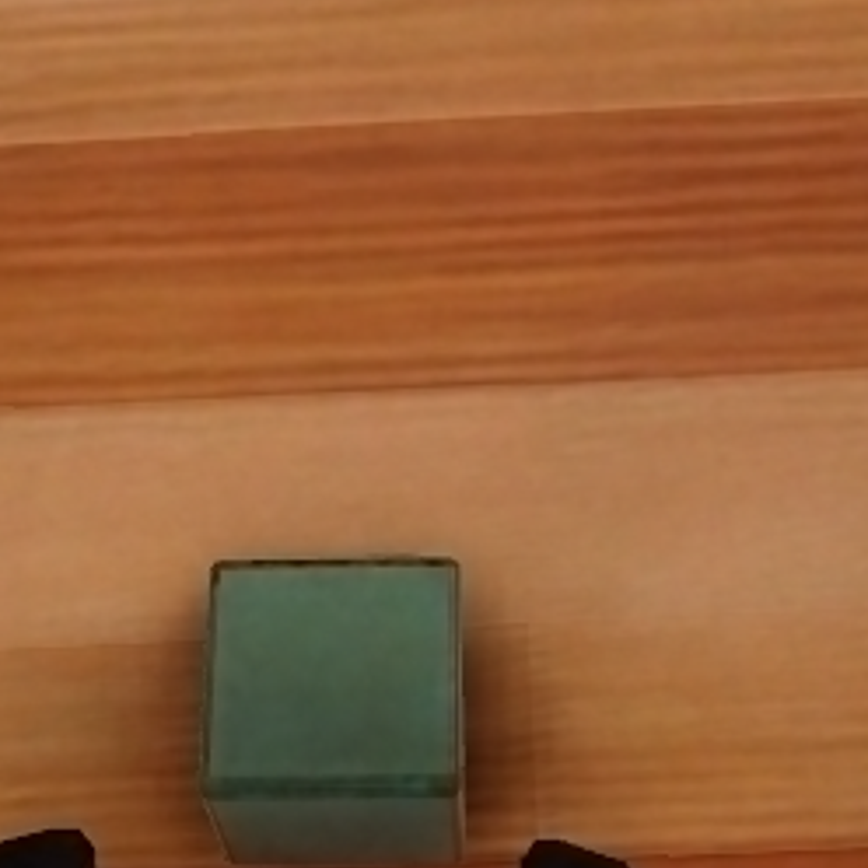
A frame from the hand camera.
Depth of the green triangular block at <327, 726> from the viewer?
9.2 inches

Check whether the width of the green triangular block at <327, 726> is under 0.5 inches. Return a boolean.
False

